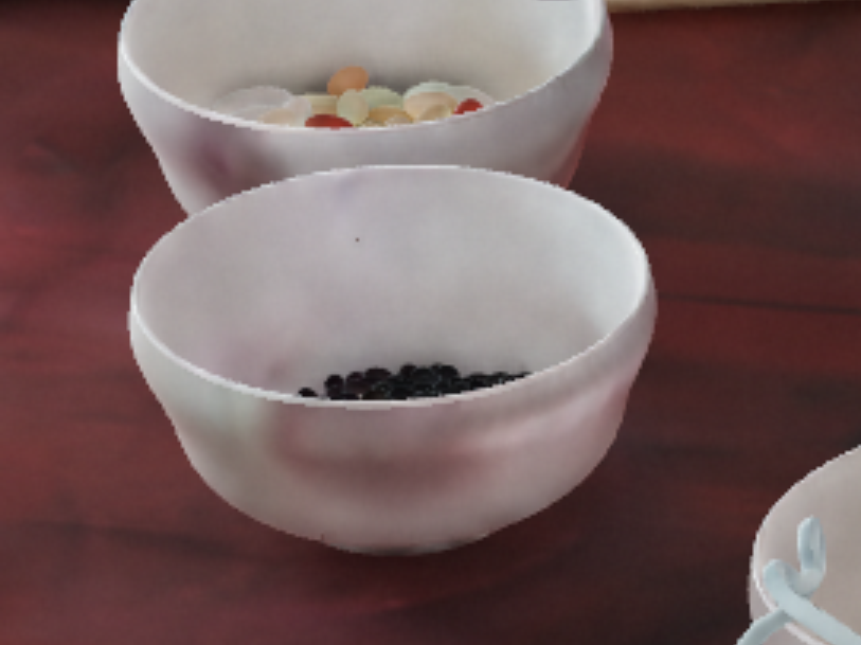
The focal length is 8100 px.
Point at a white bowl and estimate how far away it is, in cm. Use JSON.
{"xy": [519, 344], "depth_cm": 192.5}
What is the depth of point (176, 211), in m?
2.036
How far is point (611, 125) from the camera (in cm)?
207.0
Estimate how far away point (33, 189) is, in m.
2.050
